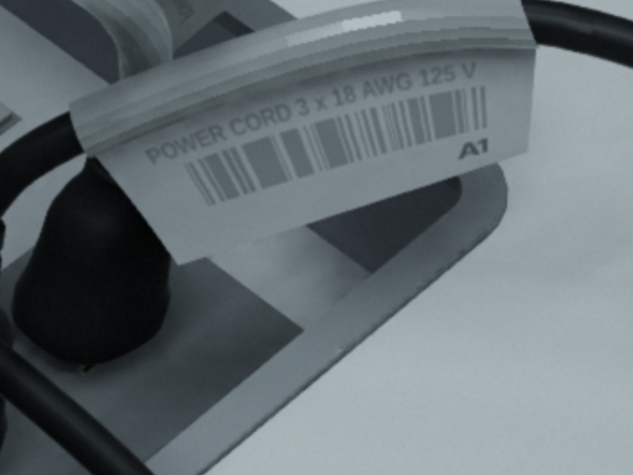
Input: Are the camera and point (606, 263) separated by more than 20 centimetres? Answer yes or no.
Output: Yes.
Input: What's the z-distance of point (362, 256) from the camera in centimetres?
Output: Around 58.1 centimetres.
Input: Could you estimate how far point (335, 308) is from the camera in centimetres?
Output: Looks like 52.9 centimetres.
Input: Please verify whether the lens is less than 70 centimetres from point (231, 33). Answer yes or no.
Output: Yes.
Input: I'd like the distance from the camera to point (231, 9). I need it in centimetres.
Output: Somewhere near 56.8 centimetres.
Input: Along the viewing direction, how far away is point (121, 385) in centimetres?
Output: It's 56.1 centimetres away.
